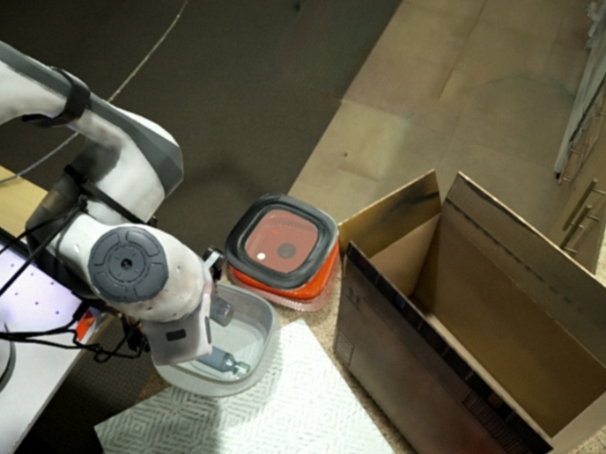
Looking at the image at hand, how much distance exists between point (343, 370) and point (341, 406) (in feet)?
0.19

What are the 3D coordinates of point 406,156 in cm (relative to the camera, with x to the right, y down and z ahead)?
(39.5, -27.1, 239.6)

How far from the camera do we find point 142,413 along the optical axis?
947mm

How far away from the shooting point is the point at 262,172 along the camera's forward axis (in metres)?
2.34

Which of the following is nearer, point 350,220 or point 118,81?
point 350,220

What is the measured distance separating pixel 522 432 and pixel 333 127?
6.347ft

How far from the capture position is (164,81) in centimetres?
261.4

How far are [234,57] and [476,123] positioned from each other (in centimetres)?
106.0

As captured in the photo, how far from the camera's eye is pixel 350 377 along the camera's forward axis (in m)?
0.99

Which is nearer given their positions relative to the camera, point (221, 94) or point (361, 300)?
point (361, 300)

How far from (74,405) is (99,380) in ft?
0.31

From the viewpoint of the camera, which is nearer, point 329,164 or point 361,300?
point 361,300

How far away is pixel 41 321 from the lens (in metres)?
0.97

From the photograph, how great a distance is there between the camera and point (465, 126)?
8.172 ft

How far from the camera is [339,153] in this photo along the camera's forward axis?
2399mm

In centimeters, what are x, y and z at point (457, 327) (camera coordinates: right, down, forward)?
(24.5, 16.0, 99.8)

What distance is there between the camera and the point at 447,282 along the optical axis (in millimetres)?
955
